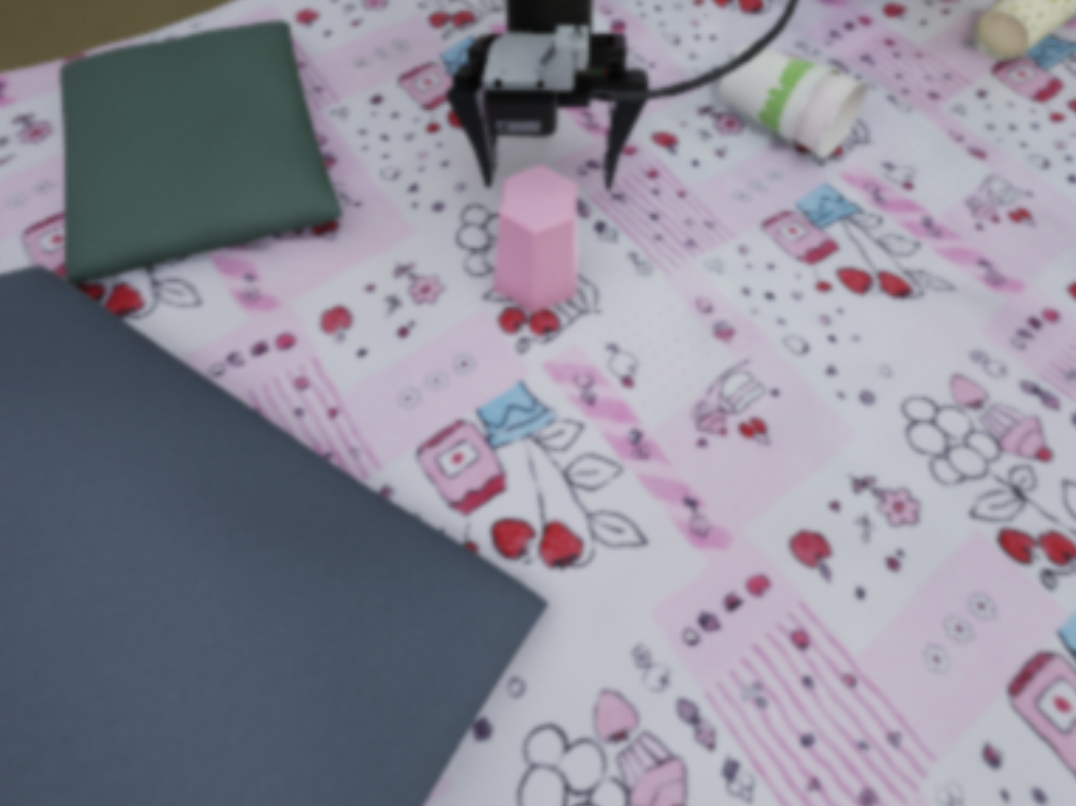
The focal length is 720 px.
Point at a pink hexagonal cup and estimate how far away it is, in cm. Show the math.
Location: (533, 221)
Opposite edges: (499, 236), (577, 242)
Apparent span = √((577 - 499)² + (242 - 236)²) = 78 px
True span ≈ 5.2 cm
Distance from the camera = focal length · true span / apparent span = 720 · 5.2 / 78 = 48.0 cm
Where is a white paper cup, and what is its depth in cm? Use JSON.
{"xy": [835, 102], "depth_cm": 59.6}
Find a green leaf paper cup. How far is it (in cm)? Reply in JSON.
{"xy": [767, 100], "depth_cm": 63.0}
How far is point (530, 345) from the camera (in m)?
0.526
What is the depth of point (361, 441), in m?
0.484
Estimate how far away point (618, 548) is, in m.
0.449
